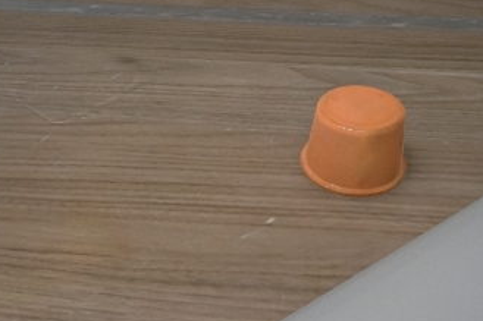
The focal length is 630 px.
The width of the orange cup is 5.2 cm.
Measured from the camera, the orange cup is 34.0 cm away.
